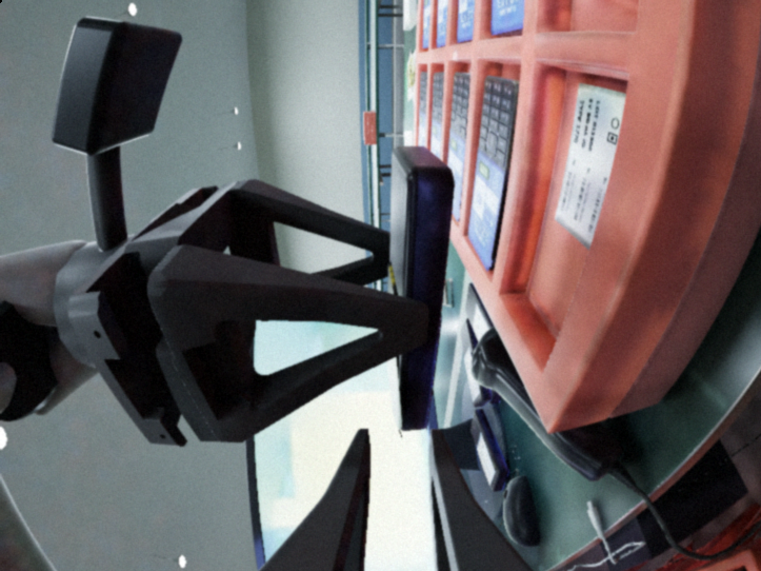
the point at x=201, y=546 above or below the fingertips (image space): Below.
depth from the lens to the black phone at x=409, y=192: 0.088 m.
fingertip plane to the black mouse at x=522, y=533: 0.036 m.
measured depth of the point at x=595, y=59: 0.079 m.
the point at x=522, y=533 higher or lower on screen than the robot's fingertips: Lower.
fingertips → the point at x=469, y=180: 0.172 m.
